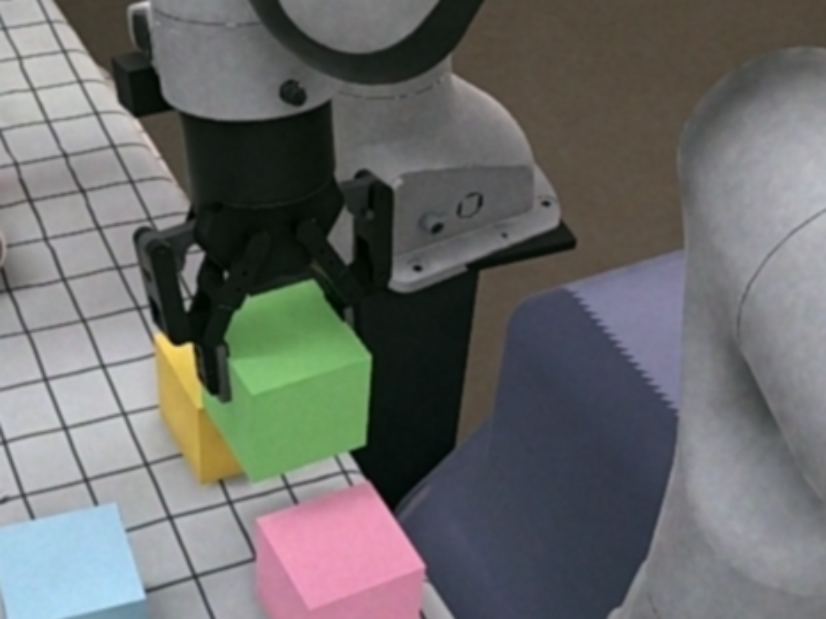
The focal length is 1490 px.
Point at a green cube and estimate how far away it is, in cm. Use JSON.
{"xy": [275, 379], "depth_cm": 77.8}
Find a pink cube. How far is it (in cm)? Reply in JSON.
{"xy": [359, 593], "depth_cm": 80.2}
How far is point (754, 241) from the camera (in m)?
0.58
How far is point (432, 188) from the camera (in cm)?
105.9
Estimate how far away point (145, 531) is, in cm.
90.1
